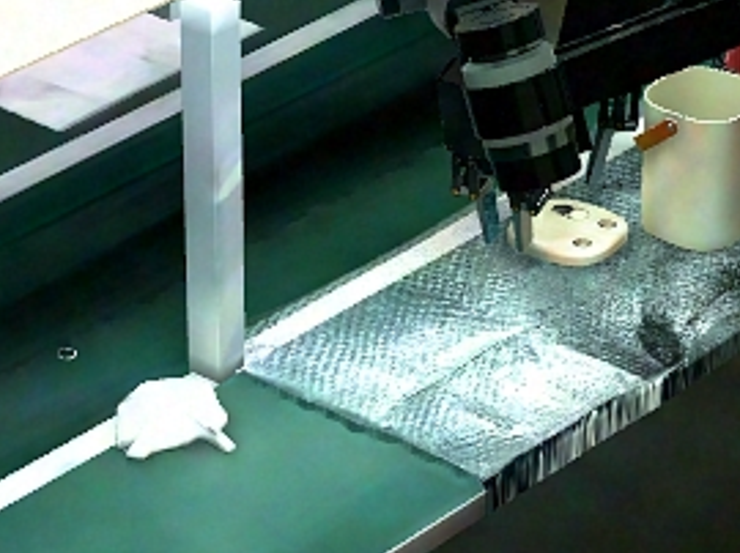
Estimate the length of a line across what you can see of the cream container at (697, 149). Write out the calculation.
Real span ≈ 19.4 cm
Edge pixels: (688, 251), (705, 68)
Span in the image = sqrt((705 - 688)^2 + (251 - 68)^2) = 184 px
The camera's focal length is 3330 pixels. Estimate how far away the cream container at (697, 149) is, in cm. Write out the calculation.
Distance from the camera = focal length * real span / span in the image = 3330 * 19.4 / 184 = 351.1 cm
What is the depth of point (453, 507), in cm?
305.8
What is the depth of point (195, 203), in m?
3.18
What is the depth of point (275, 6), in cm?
401.4
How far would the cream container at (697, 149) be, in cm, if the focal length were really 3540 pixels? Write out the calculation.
Distance from the camera = focal length * real span / span in the image = 3540 * 19.4 / 184 = 373.2 cm
